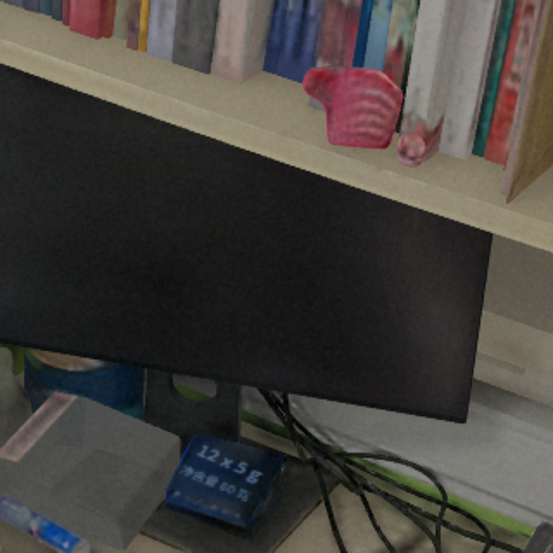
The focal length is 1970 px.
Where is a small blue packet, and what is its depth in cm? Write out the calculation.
Position in the image: (237, 496)
Edges: (178, 463), (281, 504)
Apparent size = √((281 − 178)² + (504 − 463)²) = 111 px
True size ≈ 11.0 cm
Depth = focal length × true size ÷ apparent size = 1970 × 11.0 ÷ 111 = 195.2 cm
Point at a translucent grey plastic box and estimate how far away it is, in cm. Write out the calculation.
Position in the image: (66, 446)
Edges: (12, 437), (162, 499)
Apparent size = √((162 − 12)² + (499 − 437)²) = 162 px
True size ≈ 16.1 cm
Depth = focal length × true size ÷ apparent size = 1970 × 16.1 ÷ 162 = 195.8 cm
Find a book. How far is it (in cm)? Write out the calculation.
Position in the image: (230, 54)
Edges: (214, 36), (267, 43)
Apparent size = √((267 − 214)² + (43 − 36)²) = 53 px
True size ≈ 4.7 cm
Depth = focal length × true size ÷ apparent size = 1970 × 4.7 ÷ 53 = 174.7 cm
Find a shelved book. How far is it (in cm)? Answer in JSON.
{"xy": [197, 31], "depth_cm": 166.9}
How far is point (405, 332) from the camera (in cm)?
181.4
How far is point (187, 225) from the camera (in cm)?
181.1
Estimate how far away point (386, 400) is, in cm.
186.1
